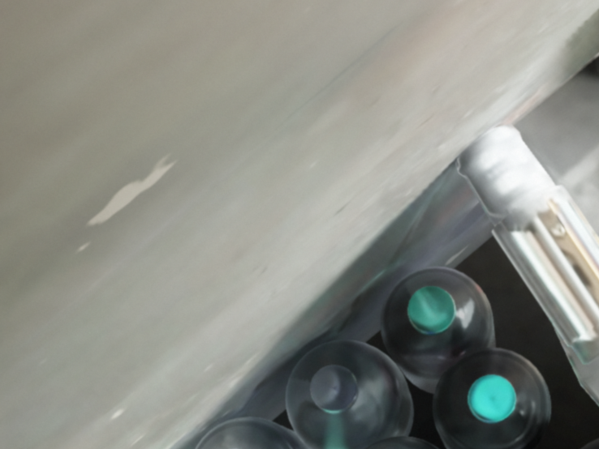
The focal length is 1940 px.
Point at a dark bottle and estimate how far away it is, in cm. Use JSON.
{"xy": [497, 434], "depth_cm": 123.4}
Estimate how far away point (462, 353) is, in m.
1.27
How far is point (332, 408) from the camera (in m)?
1.23
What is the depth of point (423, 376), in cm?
129.9
